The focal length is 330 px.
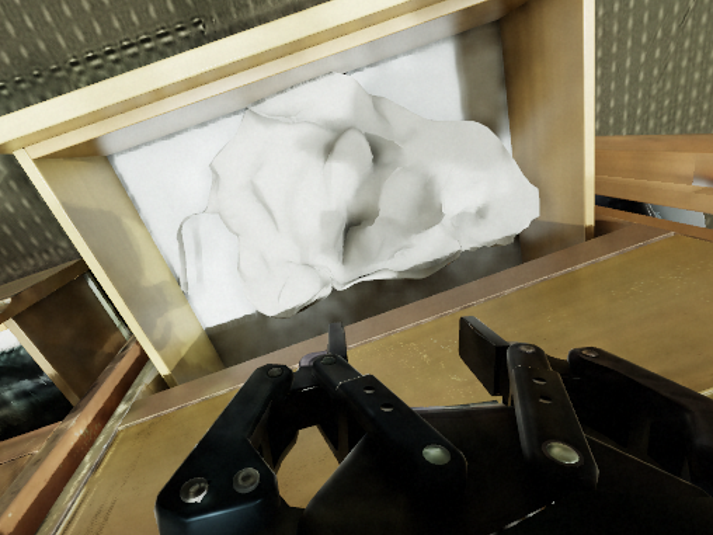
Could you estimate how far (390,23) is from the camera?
33.2 centimetres

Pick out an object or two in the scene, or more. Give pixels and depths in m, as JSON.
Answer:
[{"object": "white cloth", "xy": [364, 170], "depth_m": 0.441}]

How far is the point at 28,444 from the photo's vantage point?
32.5 cm

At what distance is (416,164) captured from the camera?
444mm

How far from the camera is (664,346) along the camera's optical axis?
9.59 inches

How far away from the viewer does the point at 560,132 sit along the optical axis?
1.442ft

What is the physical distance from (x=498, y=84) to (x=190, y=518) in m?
0.594

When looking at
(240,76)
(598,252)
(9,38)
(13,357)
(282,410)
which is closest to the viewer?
(282,410)

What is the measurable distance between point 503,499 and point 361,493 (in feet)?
0.090

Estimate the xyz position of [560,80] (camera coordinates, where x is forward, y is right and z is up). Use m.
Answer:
(0.415, 0.235, 0.217)

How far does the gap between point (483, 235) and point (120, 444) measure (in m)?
0.522

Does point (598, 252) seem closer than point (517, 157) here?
Yes

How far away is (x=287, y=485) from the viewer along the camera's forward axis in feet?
0.719

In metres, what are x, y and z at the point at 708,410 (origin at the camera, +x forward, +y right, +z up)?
(0.087, 0.086, -0.036)

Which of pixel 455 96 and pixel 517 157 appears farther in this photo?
pixel 517 157

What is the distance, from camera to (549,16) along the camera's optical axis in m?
0.402

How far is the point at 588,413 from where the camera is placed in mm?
117

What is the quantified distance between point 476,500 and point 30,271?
28.30 inches
